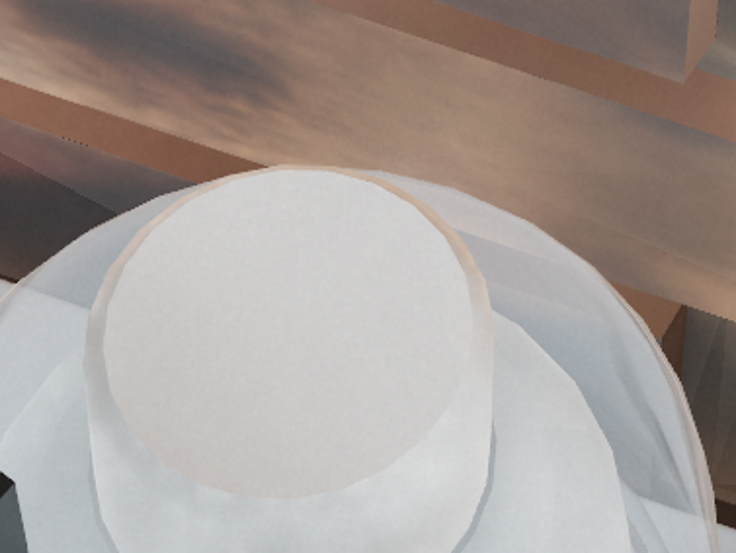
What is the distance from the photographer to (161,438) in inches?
23.98

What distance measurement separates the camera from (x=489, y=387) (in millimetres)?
616

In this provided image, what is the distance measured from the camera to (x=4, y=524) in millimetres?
486

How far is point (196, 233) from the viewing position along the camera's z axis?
61.7cm

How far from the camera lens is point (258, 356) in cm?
61.2

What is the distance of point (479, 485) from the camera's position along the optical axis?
24.93 inches

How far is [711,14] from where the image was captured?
75.5 cm
